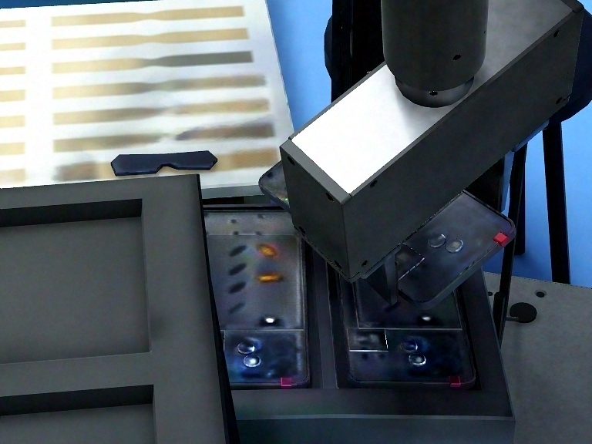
Seen from the camera, the surface at (321, 65) lies at a depth of 2.43m.
In camera coordinates, the surface at (538, 102) has a depth of 0.74m.
Depth-wise, of the surface at (241, 188) and the surface at (447, 15), the nearer is the surface at (447, 15).
